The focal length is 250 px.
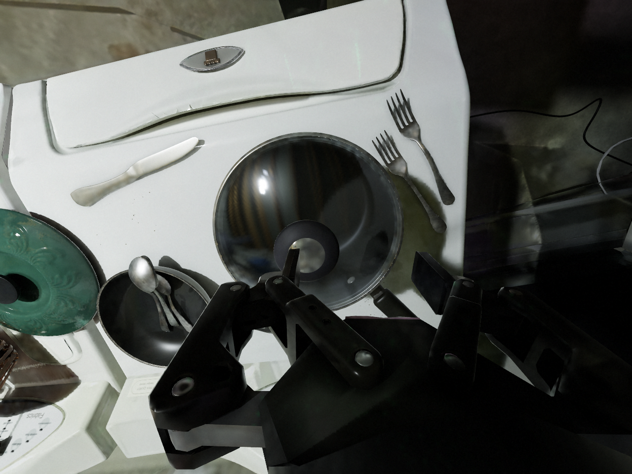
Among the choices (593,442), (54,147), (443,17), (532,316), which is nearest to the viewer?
(593,442)

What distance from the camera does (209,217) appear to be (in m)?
0.382

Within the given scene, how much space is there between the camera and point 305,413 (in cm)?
6.2

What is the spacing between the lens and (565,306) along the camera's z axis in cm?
125.7

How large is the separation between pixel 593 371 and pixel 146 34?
5.170 ft

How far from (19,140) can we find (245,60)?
372mm

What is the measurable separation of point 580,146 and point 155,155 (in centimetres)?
171.5

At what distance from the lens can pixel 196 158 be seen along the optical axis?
351mm

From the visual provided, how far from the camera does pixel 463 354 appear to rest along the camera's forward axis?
0.071m

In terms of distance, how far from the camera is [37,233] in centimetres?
37.7

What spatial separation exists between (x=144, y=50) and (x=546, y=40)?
1717 millimetres

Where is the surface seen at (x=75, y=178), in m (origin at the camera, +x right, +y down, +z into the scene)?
(-0.360, -0.087, 0.368)

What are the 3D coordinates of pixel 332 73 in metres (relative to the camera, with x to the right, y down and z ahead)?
(0.022, -0.221, 0.333)

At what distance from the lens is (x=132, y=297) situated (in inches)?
17.14

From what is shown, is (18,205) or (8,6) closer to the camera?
(18,205)

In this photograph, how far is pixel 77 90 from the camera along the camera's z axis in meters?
0.379

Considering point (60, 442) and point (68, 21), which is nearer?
point (60, 442)
